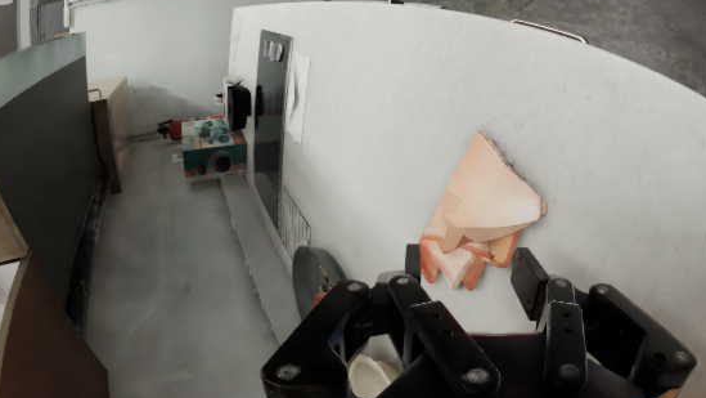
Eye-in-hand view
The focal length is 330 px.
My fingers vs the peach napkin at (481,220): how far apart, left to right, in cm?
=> Right by 2.5 cm.
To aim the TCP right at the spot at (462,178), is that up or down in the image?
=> Up.
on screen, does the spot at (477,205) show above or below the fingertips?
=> Above.
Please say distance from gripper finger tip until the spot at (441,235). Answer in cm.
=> 12.7 cm.
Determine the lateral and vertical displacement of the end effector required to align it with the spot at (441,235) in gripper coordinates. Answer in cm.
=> Left by 0.1 cm, then down by 3.4 cm.
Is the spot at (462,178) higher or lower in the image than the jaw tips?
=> Higher.
